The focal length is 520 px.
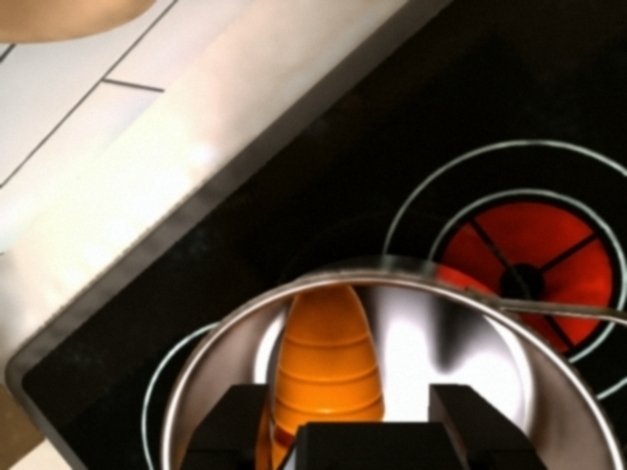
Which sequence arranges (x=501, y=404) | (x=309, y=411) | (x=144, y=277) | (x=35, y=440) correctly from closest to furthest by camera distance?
(x=309, y=411) < (x=501, y=404) < (x=144, y=277) < (x=35, y=440)

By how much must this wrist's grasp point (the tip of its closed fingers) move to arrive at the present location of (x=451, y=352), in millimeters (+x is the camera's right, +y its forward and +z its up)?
(36, 10, 16)

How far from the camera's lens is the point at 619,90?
0.503ft

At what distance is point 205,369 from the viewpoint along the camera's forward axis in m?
0.150

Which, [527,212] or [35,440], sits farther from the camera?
[35,440]

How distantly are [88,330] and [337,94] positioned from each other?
13.5 cm

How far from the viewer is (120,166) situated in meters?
0.197

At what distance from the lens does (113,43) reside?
140 mm

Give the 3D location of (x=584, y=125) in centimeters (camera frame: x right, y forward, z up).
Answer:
(8.1, 15.7, 3.3)

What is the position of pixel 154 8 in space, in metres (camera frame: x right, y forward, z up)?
(-0.042, 0.139, 0.060)

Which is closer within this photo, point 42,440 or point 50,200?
point 50,200

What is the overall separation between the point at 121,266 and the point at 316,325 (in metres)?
0.089

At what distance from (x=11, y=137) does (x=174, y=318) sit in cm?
8.6

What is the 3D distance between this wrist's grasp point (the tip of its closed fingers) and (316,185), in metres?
0.075

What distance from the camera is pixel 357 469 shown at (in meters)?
0.081

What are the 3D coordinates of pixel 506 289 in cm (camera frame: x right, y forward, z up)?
(6.3, 17.1, -1.8)

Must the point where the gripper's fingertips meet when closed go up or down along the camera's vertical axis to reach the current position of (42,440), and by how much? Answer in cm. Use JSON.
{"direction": "down", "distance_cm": 3.3}

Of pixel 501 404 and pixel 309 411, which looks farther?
pixel 501 404

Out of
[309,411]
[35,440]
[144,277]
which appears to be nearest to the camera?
[309,411]

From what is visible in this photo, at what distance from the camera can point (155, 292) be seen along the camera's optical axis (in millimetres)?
199

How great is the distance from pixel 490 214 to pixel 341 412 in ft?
0.254

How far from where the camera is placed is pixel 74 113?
0.158 meters

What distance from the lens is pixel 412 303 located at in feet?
0.579

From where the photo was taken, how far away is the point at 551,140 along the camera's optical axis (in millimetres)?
160

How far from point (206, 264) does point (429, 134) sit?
92mm

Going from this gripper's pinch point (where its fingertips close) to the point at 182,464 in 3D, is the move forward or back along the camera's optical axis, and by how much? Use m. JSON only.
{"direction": "back", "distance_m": 0.049}

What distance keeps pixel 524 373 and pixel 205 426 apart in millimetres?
105
